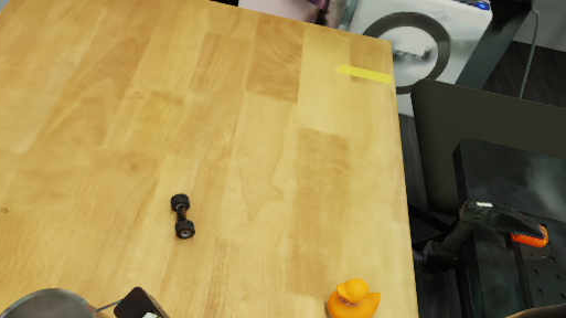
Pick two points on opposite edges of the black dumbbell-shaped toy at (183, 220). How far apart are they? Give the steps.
Actual span: about 5.0 cm
Opposite edges: (179, 194), (186, 238)
Span in pixels = sqrt((186 - 179)^2 + (238 - 194)^2) = 45 px
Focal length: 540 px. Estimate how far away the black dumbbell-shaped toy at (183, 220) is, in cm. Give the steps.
Distance = focal length * actual span / span in pixels = 540 * 5.0 / 45 = 60.0 cm
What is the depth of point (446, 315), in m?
1.475
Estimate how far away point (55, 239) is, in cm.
55.0
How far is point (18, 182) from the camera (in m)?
0.589
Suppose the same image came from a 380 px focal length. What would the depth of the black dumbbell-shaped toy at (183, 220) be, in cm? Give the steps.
Distance = focal length * actual span / span in pixels = 380 * 5.0 / 45 = 42.2 cm
